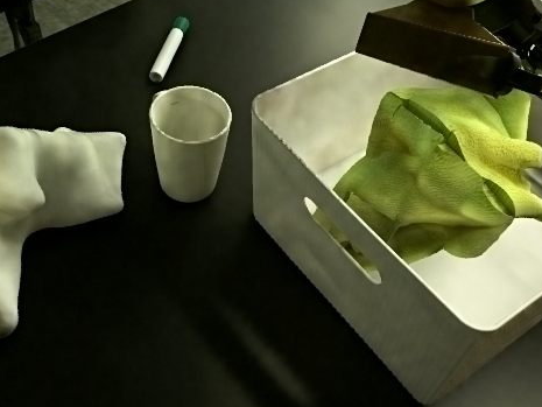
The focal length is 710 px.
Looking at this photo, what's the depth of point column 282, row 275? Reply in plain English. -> Depth: 0.730 m.
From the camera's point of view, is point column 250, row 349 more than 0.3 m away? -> Yes.
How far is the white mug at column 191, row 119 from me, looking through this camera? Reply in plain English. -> Somewhere near 0.759 m.
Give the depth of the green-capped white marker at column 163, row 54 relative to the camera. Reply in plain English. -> It's roughly 0.893 m from the lens.
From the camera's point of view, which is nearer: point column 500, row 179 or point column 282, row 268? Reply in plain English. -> Looks like point column 500, row 179.
